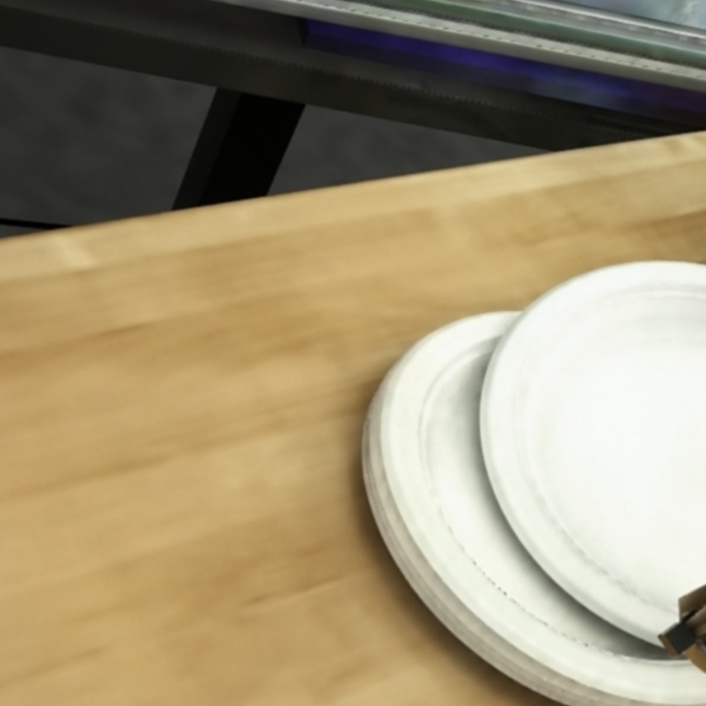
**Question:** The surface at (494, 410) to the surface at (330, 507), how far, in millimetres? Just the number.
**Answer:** 63

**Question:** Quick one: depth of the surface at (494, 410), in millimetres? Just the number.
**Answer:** 514

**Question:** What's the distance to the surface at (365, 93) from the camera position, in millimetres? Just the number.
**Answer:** 898

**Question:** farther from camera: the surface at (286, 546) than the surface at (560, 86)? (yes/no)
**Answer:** no

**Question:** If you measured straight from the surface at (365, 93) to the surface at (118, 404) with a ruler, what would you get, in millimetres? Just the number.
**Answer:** 443

